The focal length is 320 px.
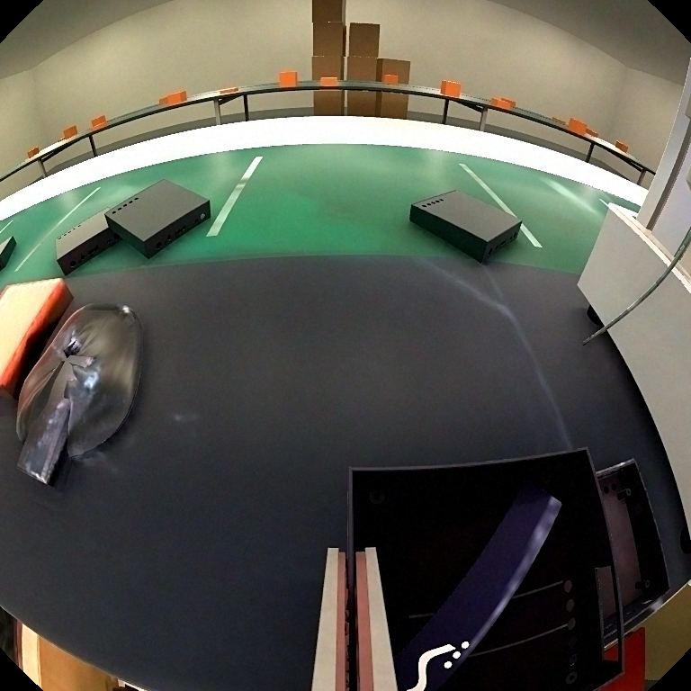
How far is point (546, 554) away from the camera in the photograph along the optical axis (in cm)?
9.4

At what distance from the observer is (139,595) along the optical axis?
0.381 ft

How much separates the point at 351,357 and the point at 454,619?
7.16 inches

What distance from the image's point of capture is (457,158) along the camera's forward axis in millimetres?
595

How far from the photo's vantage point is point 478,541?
103 millimetres

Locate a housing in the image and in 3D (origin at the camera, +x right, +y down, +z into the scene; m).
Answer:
(97, 237), at (-0.336, -0.147, 0.319)

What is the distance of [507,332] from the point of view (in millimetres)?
255

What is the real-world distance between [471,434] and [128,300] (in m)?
0.336

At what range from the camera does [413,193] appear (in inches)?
17.06

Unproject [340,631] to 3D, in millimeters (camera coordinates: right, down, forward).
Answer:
(-1, 74, 58)

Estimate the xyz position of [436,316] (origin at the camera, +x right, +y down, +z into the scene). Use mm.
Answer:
(79, -25, 264)

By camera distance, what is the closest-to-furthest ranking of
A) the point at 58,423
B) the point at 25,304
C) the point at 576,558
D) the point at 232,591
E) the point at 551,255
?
the point at 576,558, the point at 232,591, the point at 58,423, the point at 25,304, the point at 551,255

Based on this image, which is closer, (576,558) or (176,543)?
(576,558)

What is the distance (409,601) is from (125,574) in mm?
166

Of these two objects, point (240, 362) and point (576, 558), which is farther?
point (240, 362)

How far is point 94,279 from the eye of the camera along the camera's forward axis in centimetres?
29.8

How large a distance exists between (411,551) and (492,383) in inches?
6.07

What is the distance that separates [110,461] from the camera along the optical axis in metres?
0.169
